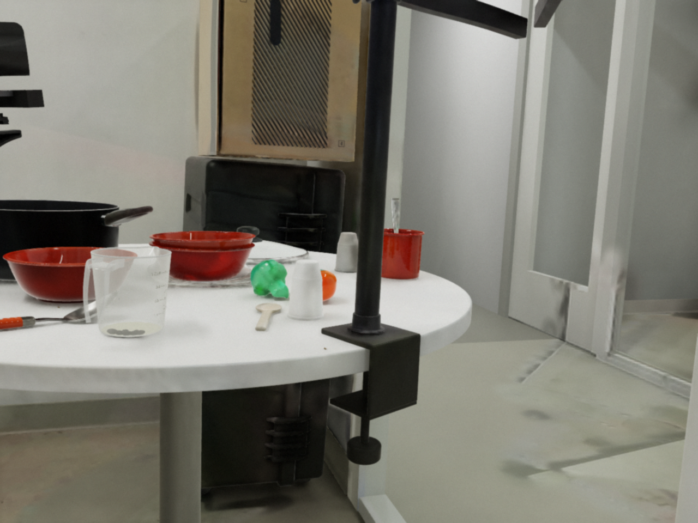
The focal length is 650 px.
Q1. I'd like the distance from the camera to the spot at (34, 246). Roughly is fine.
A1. About 92 cm.

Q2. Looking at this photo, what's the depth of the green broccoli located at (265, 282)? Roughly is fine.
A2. That's 90 cm.

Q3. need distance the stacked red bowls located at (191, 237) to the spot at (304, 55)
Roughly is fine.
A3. About 63 cm.

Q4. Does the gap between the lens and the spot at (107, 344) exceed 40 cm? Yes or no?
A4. Yes.

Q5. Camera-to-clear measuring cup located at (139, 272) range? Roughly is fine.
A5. Close to 66 cm.

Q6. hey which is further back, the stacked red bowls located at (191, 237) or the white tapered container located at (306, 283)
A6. It's the stacked red bowls.

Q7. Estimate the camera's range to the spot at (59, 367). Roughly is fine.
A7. 58 cm, roughly.

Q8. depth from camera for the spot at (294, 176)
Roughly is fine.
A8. 163 cm or so.

